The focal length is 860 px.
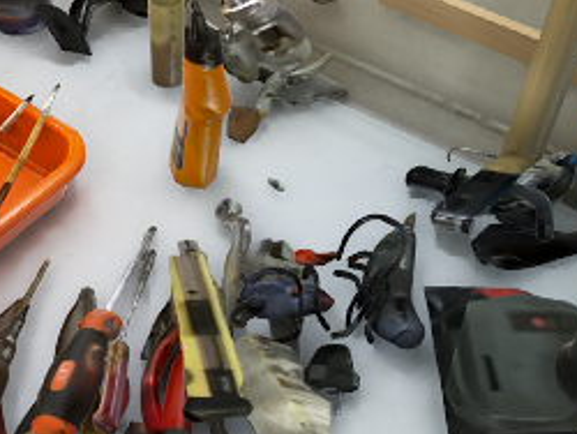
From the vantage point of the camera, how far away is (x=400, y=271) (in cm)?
58.2

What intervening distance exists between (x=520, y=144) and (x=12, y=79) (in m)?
0.425

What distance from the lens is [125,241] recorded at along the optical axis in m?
0.621

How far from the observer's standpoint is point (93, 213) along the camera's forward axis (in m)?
0.636

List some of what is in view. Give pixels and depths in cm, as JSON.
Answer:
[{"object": "orange oil bottle", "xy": [185, 155], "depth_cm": 64.0}]

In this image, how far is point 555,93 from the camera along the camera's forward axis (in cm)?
62.2

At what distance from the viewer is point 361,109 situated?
74.6 centimetres

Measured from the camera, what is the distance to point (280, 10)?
2.237 feet

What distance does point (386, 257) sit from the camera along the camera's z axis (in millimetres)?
590

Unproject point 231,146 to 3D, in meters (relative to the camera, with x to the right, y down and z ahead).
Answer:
(-0.046, -0.057, 0.696)

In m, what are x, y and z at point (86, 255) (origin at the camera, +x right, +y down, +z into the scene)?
(-0.141, 0.026, 0.610)

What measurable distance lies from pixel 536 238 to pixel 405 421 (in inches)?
7.16

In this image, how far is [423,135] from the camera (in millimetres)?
730

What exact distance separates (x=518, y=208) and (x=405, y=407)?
17.2cm
